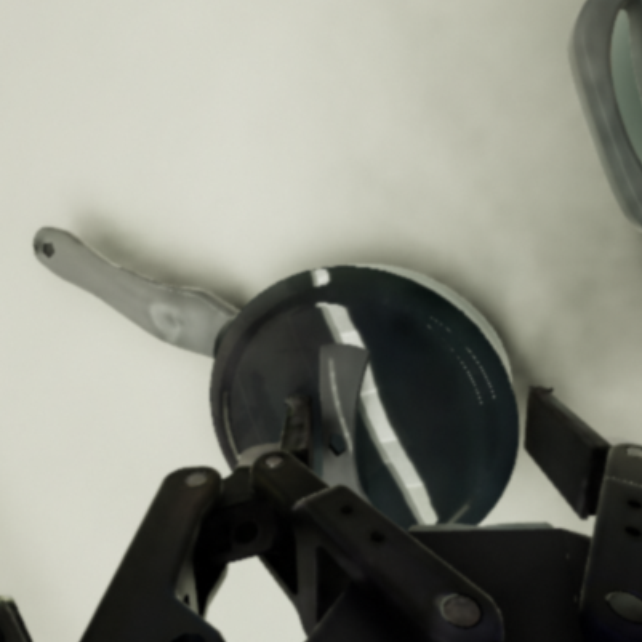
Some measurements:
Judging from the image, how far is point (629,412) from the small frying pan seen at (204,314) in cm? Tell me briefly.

Straight line: 16.5 cm.

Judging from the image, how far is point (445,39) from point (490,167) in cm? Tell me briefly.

Straight line: 4.6 cm.

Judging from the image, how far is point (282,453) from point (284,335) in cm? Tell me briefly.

Straight line: 4.9 cm.

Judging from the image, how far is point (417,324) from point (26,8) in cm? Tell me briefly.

Straight line: 21.4 cm.

